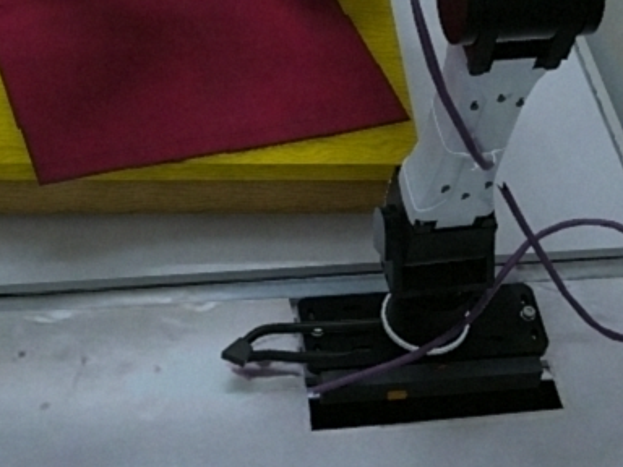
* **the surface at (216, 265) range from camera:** 1.25 m
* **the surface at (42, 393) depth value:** 1.13 m
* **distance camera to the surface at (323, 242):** 1.28 m
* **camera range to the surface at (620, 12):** 1.49 m
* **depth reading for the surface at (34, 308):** 1.21 m
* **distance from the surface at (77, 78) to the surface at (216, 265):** 0.20 m
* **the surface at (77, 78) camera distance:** 1.25 m
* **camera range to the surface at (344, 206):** 1.29 m
